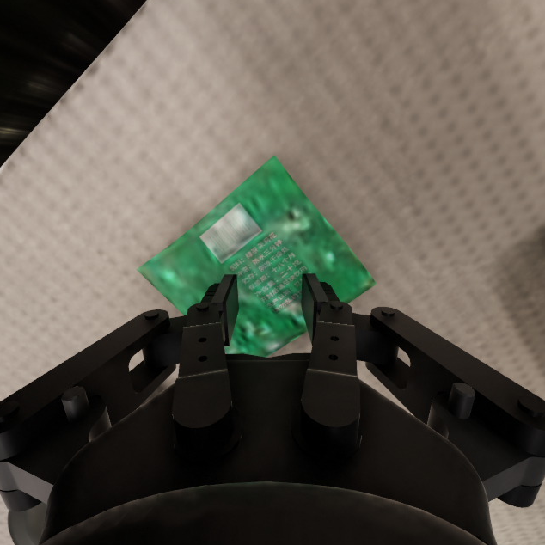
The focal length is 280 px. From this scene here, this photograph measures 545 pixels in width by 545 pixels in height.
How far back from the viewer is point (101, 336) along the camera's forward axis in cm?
17.6

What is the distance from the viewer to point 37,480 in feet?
0.201

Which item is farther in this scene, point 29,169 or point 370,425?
point 29,169

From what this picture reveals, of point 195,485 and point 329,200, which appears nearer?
point 195,485

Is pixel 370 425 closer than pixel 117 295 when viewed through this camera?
Yes

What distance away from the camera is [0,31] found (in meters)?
0.300

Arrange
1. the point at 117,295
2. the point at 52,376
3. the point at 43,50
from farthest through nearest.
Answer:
the point at 43,50 > the point at 117,295 > the point at 52,376

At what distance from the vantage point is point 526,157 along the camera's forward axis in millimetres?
140

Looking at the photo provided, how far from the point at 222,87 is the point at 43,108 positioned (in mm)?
489

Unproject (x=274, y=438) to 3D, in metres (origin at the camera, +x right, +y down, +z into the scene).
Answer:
(0.000, 0.035, 0.061)

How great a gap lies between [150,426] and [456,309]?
0.174m

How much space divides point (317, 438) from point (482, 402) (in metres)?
0.045

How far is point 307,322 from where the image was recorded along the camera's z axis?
5.55 inches

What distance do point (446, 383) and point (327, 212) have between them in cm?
9.5

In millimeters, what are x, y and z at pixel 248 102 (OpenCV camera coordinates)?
(-11, -80, 131)

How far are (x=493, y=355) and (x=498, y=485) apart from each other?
151 millimetres

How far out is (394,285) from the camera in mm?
164

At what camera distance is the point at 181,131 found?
13.5 centimetres

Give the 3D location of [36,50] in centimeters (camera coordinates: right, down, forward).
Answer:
(-29.7, -28.0, 34.7)

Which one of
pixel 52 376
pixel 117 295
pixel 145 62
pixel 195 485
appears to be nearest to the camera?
pixel 195 485

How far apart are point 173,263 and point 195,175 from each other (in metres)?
0.049

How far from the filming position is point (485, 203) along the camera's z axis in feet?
0.484

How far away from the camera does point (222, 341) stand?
0.275ft
